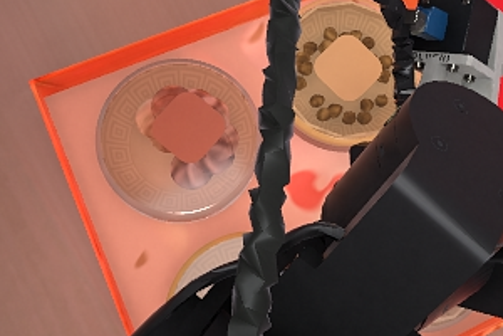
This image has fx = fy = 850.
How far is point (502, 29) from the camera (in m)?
0.39
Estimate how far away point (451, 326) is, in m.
0.61
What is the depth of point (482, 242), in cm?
24.7
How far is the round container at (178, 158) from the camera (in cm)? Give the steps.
Real size ≈ 11.2 cm
Endpoints: (178, 58), (178, 219)
Size in pixels = 219 - 58 = 161 px
Depth = focal length × real size / size in pixels = 850 × 11.2 / 161 = 59.1 cm
